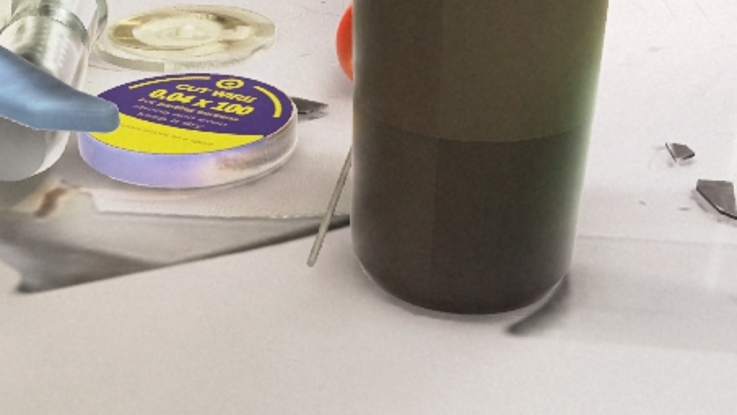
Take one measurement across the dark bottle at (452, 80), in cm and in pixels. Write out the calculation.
Real size ≈ 3.9 cm
Edge pixels: (353, 80), (598, 81)
Size in the image = sqrt((598 - 353)^2 + (81 - 80)^2) = 245 px
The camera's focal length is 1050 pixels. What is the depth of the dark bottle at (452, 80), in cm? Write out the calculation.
Distance from the camera = focal length * real size / size in the image = 1050 * 3.9 / 245 = 16.7 cm
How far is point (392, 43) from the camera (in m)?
0.16
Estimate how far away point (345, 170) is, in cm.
19.9
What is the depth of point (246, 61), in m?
0.29
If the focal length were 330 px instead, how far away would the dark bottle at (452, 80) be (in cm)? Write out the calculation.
Distance from the camera = focal length * real size / size in the image = 330 * 3.9 / 245 = 5.3 cm
